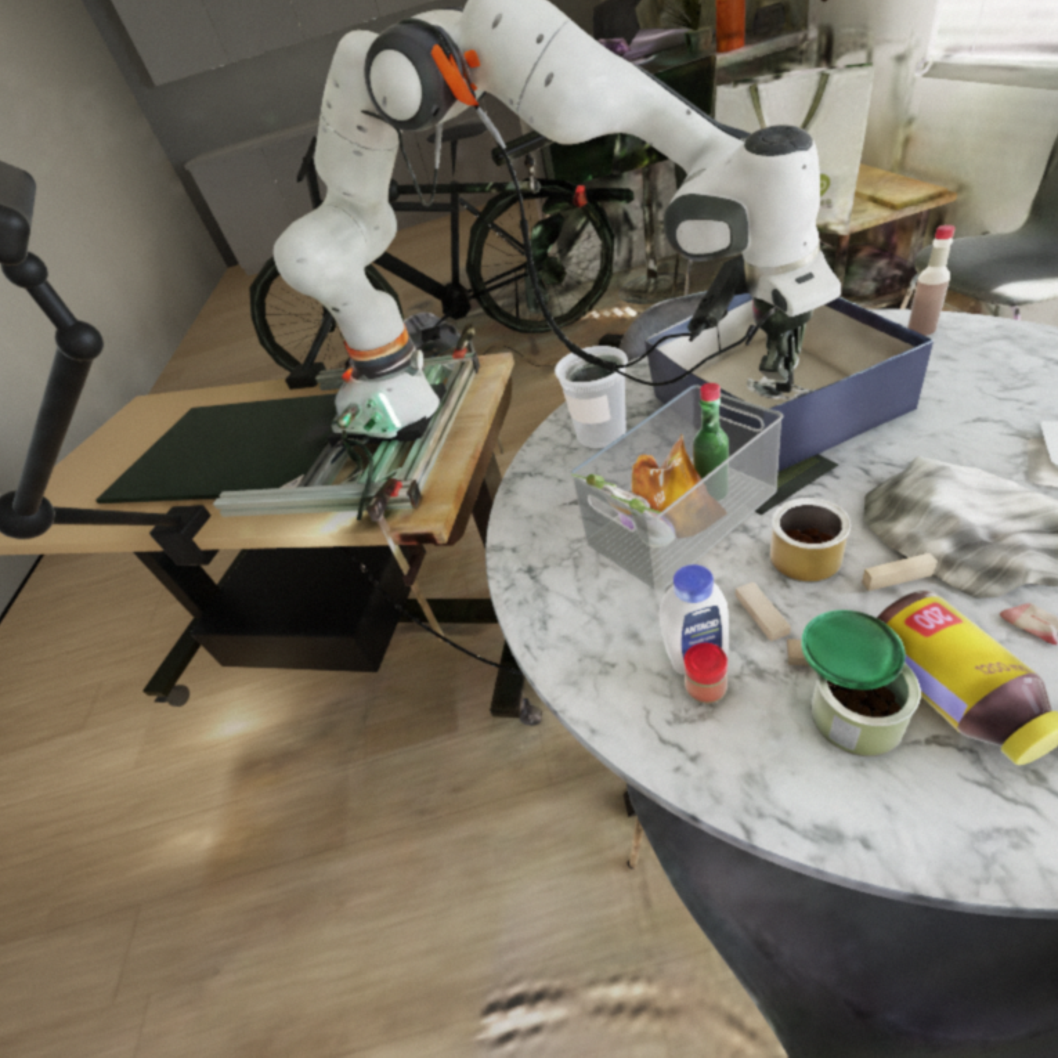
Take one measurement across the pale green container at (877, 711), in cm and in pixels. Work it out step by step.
Physical size ≈ 9.4 cm
Opposite edges: (813, 719), (918, 706)
Size in pixels = √((918 - 813)² + (719 - 706)²) = 106 px
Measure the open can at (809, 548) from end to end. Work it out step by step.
Physical size ≈ 10.6 cm
Opposite edges: (808, 583), (812, 498)
Size in pixels = √((812 - 808)² + (583 - 498)²) = 85 px
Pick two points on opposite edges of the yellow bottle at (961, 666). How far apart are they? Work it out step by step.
Physical size ≈ 8.2 cm
Opposite edges: (931, 705), (987, 635)
Size in pixels = √((987 - 931)² + (705 - 635)²) = 90 px
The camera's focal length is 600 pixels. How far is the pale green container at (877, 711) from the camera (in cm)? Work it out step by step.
Distance = focal length × physical size / size in pixels = 600 × 9.4 / 106 = 53.2 cm
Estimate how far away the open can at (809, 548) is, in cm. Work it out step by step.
Distance = focal length × physical size / size in pixels = 600 × 10.6 / 85 = 74.8 cm
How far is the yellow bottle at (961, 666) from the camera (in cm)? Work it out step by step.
Distance = focal length × physical size / size in pixels = 600 × 8.2 / 90 = 54.7 cm
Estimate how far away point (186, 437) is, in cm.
143.6
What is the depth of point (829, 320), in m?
0.985
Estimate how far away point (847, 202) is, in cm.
204.8
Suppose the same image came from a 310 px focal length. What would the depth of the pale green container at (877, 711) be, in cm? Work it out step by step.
Distance = focal length × physical size / size in pixels = 310 × 9.4 / 106 = 27.5 cm
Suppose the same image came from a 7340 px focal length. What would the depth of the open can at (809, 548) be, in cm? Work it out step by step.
Distance = focal length × physical size / size in pixels = 7340 × 10.6 / 85 = 915.3 cm
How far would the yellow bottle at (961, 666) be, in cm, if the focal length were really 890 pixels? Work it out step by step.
Distance = focal length × physical size / size in pixels = 890 × 8.2 / 90 = 81.1 cm
